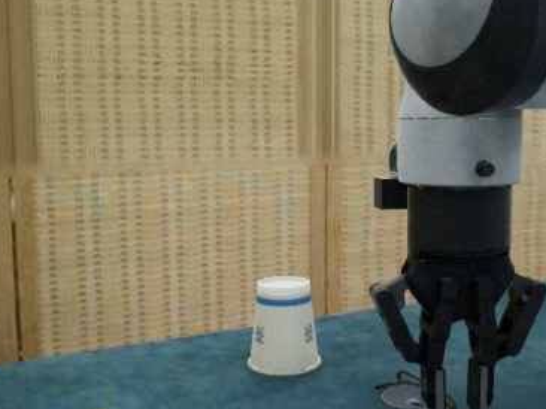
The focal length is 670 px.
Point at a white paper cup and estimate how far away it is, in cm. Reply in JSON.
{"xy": [287, 332], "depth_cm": 63.5}
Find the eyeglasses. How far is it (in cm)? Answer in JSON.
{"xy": [403, 391], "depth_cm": 58.7}
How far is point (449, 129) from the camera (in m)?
0.447
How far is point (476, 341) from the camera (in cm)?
51.3
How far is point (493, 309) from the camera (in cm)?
48.6
